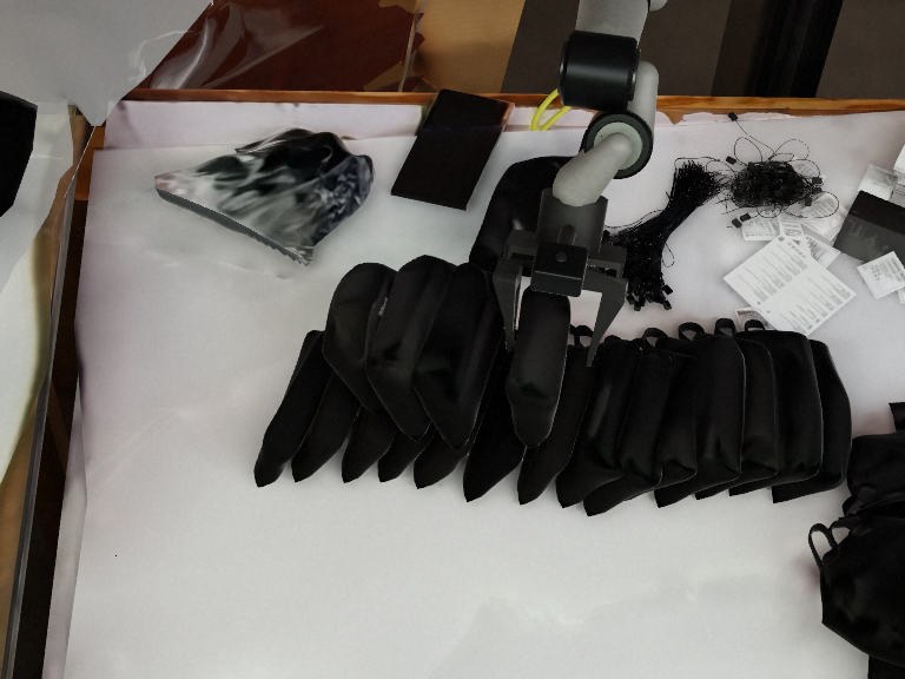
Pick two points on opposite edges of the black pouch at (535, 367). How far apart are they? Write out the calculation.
Actual size ≈ 4.6 cm
Endpoints: (511, 363), (564, 373)
Apparent size = sqrt((564 - 511)^2 + (373 - 363)^2) = 54 px
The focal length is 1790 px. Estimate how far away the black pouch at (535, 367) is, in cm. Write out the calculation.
Distance = focal length * actual size / apparent size = 1790 * 4.6 / 54 = 152.5 cm
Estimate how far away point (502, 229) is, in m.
1.758
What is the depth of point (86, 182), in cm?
208.3
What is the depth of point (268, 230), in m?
1.765
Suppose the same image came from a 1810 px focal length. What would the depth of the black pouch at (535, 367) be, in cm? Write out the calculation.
Distance = focal length * actual size / apparent size = 1810 * 4.6 / 54 = 154.2 cm
